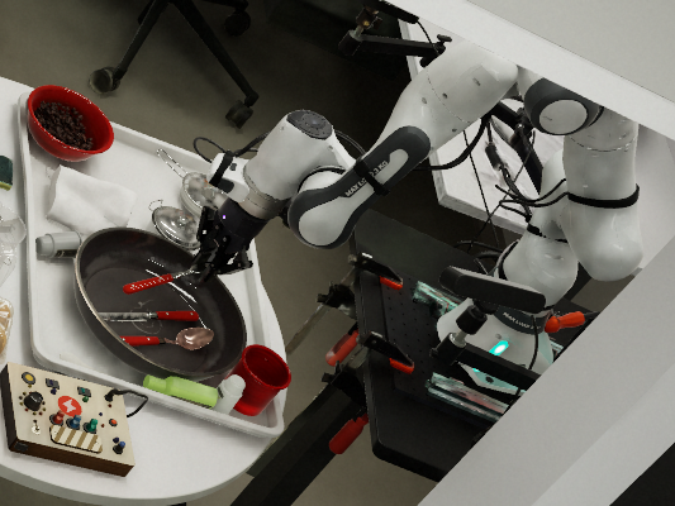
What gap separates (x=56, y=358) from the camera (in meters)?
3.045

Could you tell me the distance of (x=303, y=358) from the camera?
4.750 m

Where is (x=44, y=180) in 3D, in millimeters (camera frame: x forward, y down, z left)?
(3382, -121, 486)

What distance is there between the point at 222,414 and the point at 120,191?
435mm

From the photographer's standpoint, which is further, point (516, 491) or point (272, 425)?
point (272, 425)

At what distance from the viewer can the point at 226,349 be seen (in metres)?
3.305

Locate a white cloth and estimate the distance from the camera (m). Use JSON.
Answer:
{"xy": [74, 195], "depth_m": 3.334}

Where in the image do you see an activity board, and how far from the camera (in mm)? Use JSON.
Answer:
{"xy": [77, 424], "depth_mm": 2963}

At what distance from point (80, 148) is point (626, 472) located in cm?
205.8

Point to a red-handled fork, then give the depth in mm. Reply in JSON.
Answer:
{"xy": [146, 282], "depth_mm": 3214}

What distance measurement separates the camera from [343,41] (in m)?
3.597

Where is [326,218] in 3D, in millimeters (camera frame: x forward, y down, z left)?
(3031, -52, 17)

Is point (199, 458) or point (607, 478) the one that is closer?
point (607, 478)

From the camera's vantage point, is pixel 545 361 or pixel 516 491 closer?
pixel 516 491

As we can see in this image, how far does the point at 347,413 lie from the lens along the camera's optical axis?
3.455m

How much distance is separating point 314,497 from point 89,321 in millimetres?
1384

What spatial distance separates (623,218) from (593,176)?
91 millimetres

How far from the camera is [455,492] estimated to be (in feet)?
5.413

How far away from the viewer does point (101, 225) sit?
10.967ft

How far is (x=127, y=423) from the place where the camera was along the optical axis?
3.042 meters
